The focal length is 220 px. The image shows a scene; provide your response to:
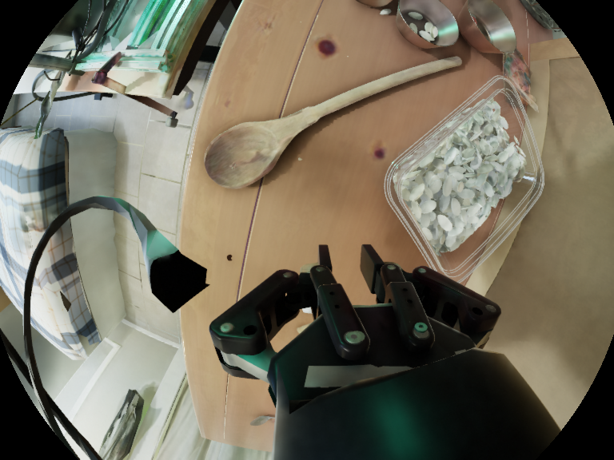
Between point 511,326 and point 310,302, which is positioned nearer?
point 310,302

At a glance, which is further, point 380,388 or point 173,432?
point 173,432

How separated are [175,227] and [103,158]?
2.123 ft

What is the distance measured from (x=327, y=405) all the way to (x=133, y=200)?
1519 mm

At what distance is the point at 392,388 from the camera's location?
1.21 inches

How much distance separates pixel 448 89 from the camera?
179mm

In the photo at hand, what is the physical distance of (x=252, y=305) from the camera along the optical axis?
0.091m

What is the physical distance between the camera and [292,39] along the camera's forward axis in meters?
0.163

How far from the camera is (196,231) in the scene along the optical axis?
0.759ft

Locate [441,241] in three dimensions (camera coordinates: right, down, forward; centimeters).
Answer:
(12.8, 1.1, 18.6)

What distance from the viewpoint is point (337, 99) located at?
0.176 meters

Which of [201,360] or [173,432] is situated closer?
[201,360]

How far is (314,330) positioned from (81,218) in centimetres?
148.0

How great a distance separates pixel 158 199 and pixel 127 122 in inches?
21.17

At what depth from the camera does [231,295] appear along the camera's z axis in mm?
262

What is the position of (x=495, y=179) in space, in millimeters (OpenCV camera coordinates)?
(188, -51, 163)

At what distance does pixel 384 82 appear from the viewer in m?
0.170
